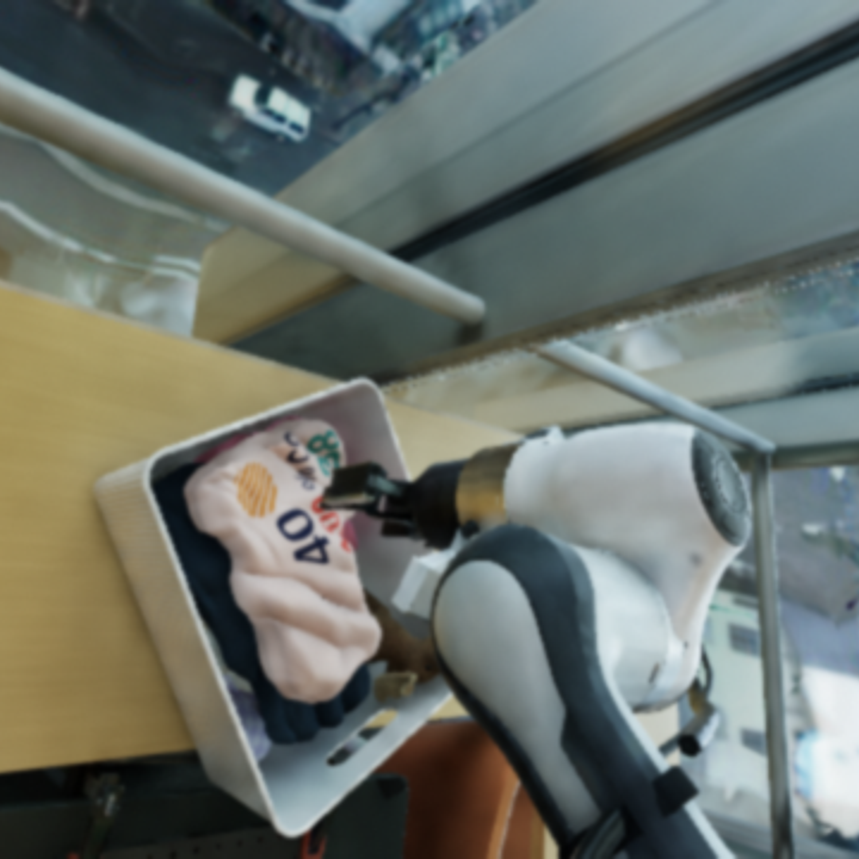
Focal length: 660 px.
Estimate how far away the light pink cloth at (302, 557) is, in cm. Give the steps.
True size ≈ 25.4 cm
Edges: (247, 439), (355, 667)
Size in the image = sqrt((355 - 247)^2 + (667 - 439)^2) = 252 px
Distance = focal length * true size / size in the image = 660 * 25.4 / 252 = 66.5 cm
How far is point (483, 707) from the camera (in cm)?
33.0
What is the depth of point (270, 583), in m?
0.628
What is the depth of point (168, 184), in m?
0.600
